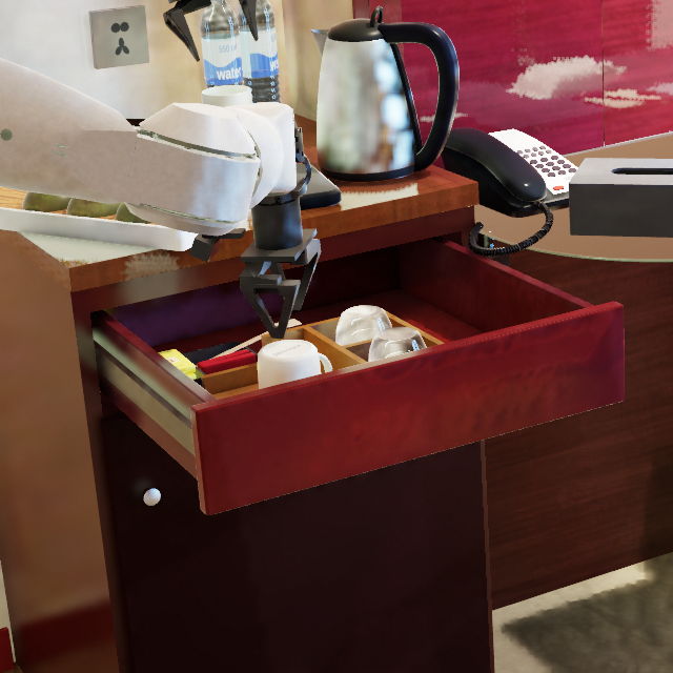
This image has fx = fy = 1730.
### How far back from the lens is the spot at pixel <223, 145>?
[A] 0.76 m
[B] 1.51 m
[B]

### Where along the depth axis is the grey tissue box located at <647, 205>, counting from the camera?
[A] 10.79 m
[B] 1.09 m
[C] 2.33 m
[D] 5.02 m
[C]

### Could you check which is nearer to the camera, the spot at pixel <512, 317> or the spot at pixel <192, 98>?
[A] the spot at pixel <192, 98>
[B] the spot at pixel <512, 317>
[B]

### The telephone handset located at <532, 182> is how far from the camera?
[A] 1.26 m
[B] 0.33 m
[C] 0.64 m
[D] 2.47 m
[D]

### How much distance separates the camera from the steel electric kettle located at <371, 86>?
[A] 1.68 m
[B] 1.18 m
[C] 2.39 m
[C]

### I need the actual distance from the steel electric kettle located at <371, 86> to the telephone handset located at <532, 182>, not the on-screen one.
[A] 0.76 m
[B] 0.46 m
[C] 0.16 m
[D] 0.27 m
[D]

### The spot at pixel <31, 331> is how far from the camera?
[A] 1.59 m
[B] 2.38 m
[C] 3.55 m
[B]

